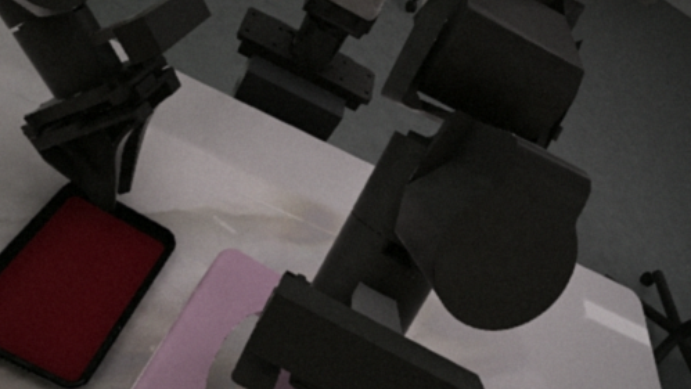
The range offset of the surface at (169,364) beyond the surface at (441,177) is 9.9 cm.
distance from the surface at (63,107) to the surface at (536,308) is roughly 35.8 cm
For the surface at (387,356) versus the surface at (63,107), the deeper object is the surface at (63,107).
